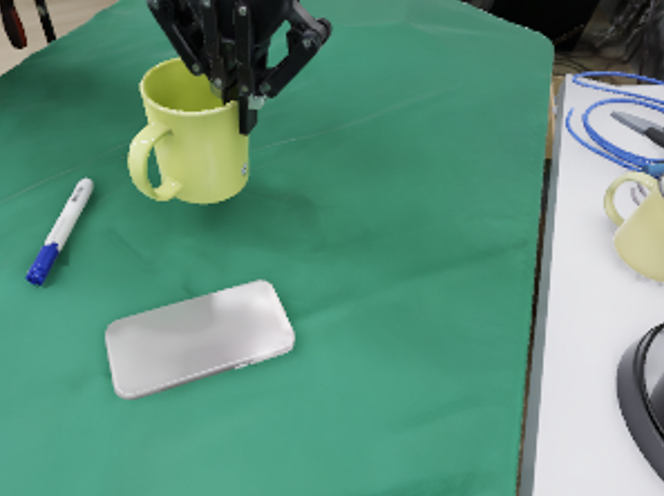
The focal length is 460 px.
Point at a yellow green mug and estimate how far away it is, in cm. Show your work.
Location: (175, 117)
Edge pixels: (141, 130), (239, 130)
Span in pixels = 239 - 141 = 98 px
Real span ~ 7.6 cm
Depth = focal length * real span / span in pixels = 460 * 7.6 / 98 = 35.7 cm
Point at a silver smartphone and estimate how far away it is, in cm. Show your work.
Location: (206, 340)
Edge pixels: (109, 364), (283, 312)
Span in pixels = sqrt((283 - 109)**2 + (364 - 312)**2) = 182 px
Real span ~ 14.7 cm
Depth = focal length * real span / span in pixels = 460 * 14.7 / 182 = 37.2 cm
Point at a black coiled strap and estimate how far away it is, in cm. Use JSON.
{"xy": [644, 443], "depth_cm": 37.8}
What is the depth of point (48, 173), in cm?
50.5
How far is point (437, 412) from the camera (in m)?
0.37
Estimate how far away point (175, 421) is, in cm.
34.7
